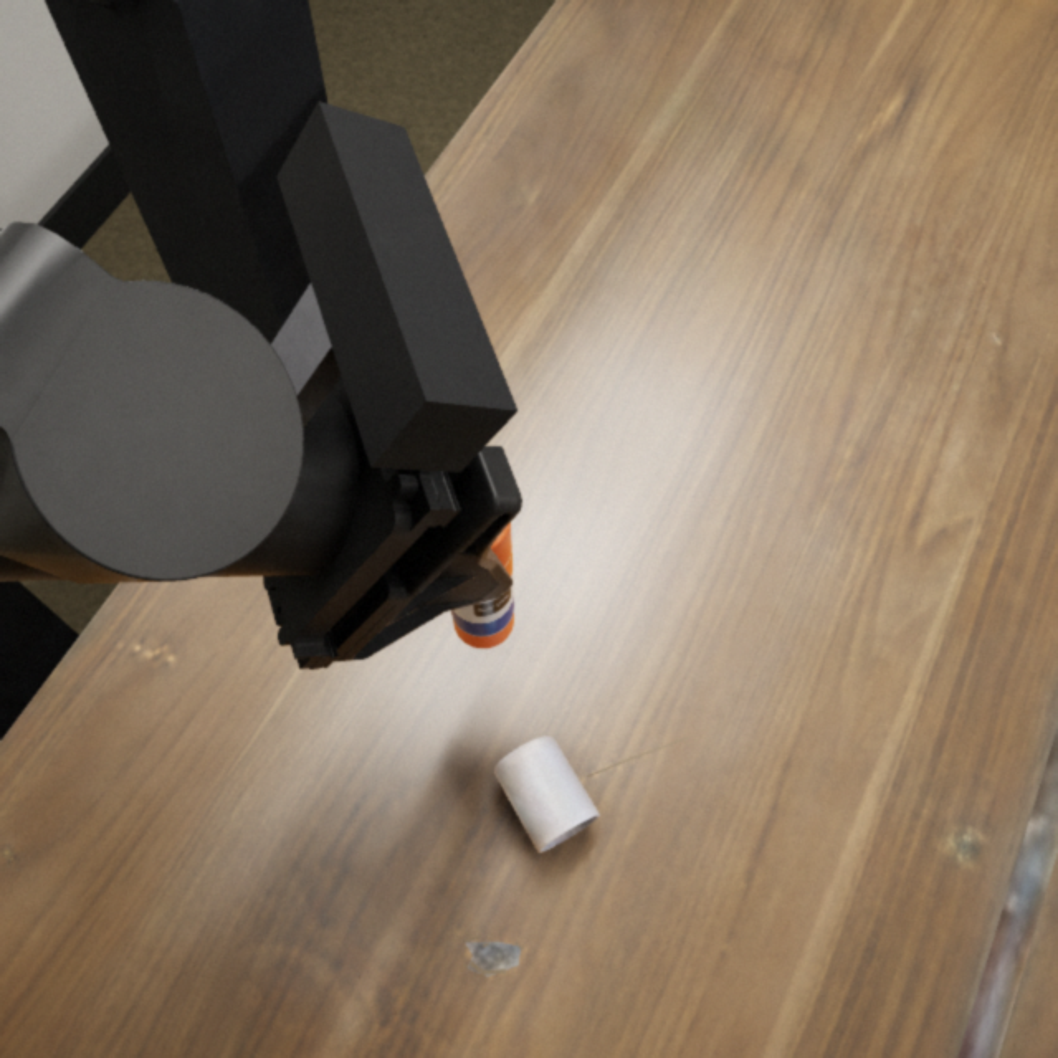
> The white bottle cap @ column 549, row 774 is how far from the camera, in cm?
About 49.7 cm from the camera.
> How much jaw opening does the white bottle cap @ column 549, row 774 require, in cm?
Around 3.3 cm, I'd say.
